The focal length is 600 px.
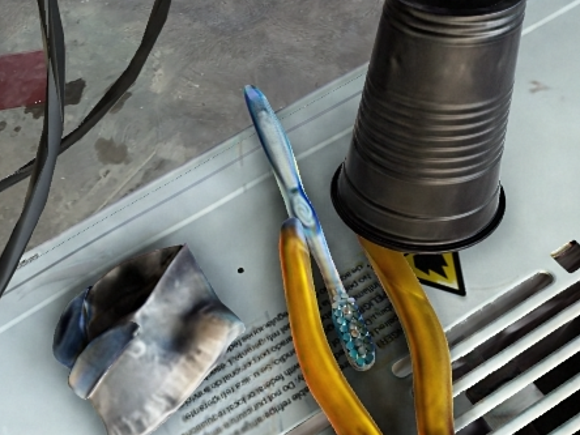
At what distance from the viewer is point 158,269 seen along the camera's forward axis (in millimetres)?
283

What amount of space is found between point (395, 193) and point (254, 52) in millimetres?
1771

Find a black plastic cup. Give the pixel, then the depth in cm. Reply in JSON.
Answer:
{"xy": [431, 126], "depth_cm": 23.2}

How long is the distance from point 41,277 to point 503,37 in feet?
0.762

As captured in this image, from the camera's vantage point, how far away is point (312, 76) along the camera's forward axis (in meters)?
1.877

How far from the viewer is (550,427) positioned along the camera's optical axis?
492 mm

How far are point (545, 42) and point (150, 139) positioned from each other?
5.052ft

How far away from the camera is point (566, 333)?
452mm

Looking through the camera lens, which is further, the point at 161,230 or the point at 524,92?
the point at 524,92

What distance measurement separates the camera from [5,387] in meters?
0.266

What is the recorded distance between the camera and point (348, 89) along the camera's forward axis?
0.346 meters

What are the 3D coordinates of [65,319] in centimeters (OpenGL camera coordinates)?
(-10.5, -4.8, -27.2)

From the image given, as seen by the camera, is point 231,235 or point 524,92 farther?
point 524,92

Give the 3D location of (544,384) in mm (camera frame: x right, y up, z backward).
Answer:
(199, -132, -484)

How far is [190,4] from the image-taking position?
2.080 metres

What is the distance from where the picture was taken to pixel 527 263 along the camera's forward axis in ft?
0.906

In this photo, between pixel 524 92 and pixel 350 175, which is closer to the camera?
pixel 350 175

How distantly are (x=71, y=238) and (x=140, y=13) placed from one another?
76.10 inches
